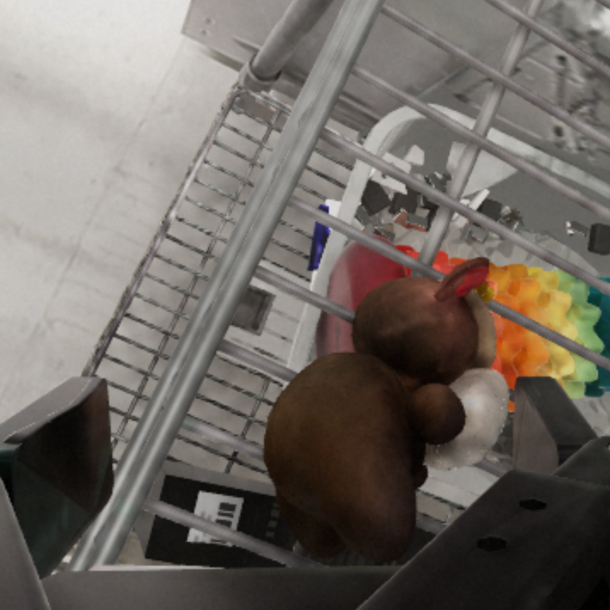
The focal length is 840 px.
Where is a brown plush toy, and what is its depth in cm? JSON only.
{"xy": [375, 433], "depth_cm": 16.8}
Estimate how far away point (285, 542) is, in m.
0.665
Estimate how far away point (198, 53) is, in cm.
94.7
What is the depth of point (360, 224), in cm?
70.9
